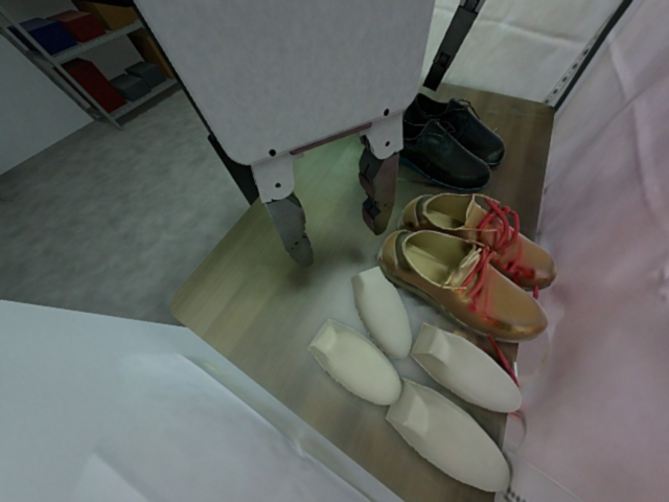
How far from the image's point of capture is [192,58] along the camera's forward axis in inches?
3.73

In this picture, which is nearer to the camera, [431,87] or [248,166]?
[431,87]

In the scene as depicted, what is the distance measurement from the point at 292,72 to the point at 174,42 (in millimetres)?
55

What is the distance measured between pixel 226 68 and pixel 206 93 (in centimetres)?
1.7

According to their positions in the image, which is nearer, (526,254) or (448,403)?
(448,403)

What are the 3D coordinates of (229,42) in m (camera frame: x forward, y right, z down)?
(0.096, -0.052, -0.103)

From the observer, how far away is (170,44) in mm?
89

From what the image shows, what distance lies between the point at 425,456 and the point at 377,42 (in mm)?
410

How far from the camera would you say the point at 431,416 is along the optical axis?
23.9cm

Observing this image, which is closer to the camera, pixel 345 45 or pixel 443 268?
pixel 345 45

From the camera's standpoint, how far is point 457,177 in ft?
1.443

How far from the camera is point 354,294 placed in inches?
13.80

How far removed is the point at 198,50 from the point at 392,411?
15.41 inches

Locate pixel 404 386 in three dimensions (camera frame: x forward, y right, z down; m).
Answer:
(0.279, 0.099, 0.194)

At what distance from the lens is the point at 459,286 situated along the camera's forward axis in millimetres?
279

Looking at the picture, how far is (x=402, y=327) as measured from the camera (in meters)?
0.301

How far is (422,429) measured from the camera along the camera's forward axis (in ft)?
0.768
